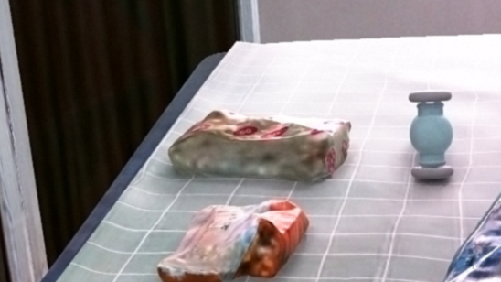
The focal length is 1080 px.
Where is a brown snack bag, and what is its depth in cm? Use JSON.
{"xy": [254, 157], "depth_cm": 94.0}
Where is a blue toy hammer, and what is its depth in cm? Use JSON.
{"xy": [436, 133], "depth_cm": 88.0}
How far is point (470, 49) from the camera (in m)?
1.292
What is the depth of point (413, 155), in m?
0.965
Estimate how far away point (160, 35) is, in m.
1.522
